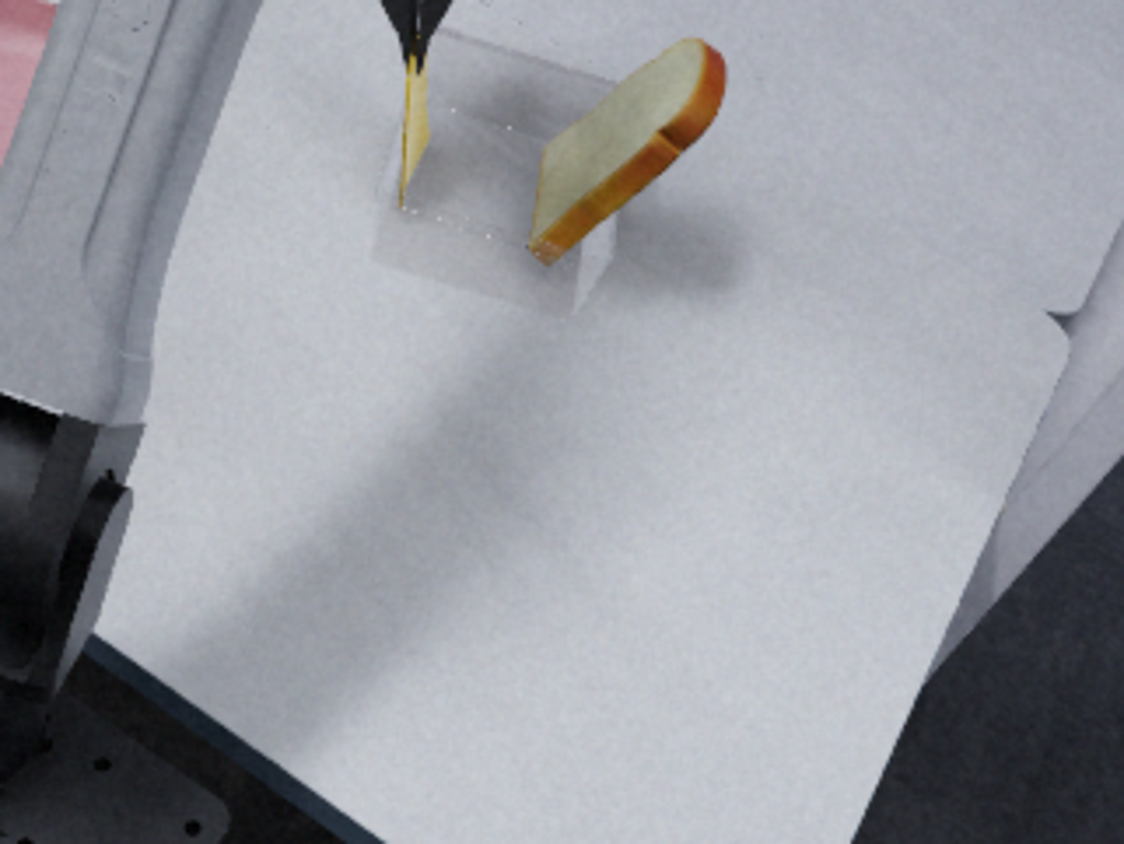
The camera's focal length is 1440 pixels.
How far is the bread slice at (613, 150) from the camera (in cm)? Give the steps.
Real size ~ 13.9 cm
Edge pixels: (532, 219), (724, 57)
Size in the image = sqrt((724 - 532)**2 + (219 - 57)**2) = 251 px
Depth = focal length * real size / size in the image = 1440 * 13.9 / 251 = 79.7 cm
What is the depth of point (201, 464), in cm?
67.9
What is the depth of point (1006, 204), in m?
1.029
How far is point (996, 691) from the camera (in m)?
1.737
